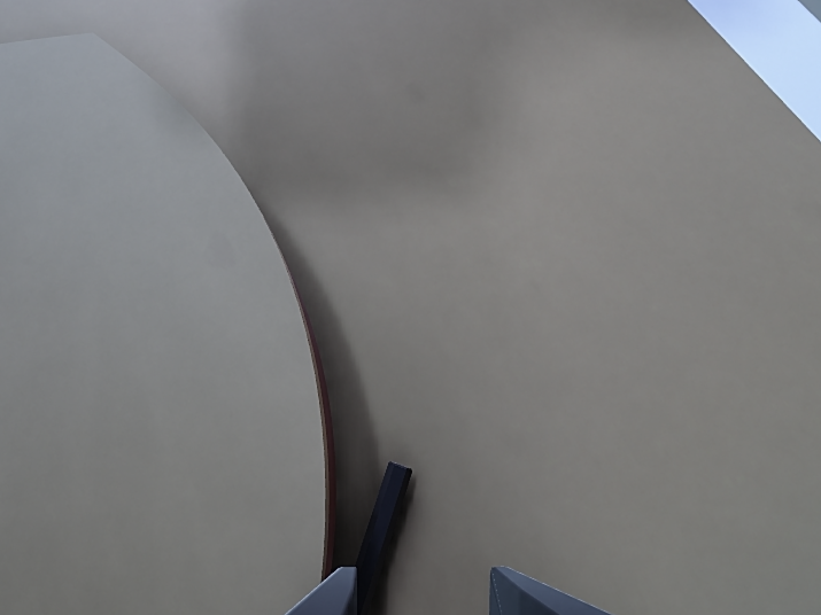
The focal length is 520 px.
The lateral offset of the black pencil from the gripper fingertips is 0.4 cm left.
The left/right gap between the gripper fingers and the surface at (x=682, y=589) measures 7.3 cm right.
Before approaching the surface at (x=703, y=87), the arm must first move 10.3 cm right and 11.5 cm up.
Compared with the fingertips, the surface at (x=33, y=536) sits off to the side by 8.8 cm left.
The approach depth from the fingertips to the black pencil is about 5.4 cm.
